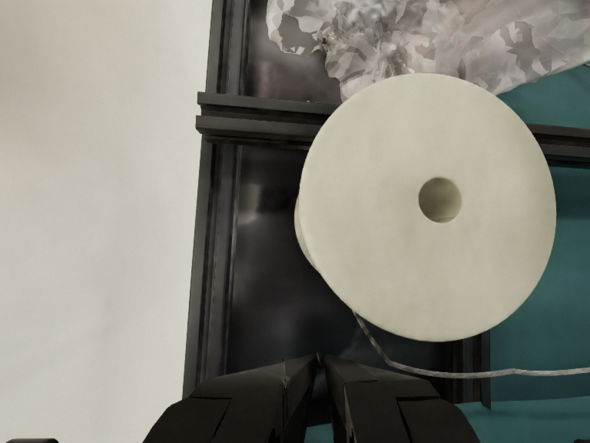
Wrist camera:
Relative to the camera, the point at (399,104) sits at a depth of 3 inches.
The 3D distance between the white wire spool seen at (409,241) and the point at (259,119) comes to 4 inches.
From the viewpoint of this photo, the point at (470,144) is 3 inches away.
In this photo, of the point at (240,20) and the point at (306,161), the more distant one is the point at (240,20).
The white wire spool seen at (409,241) is at a depth of 3 inches.
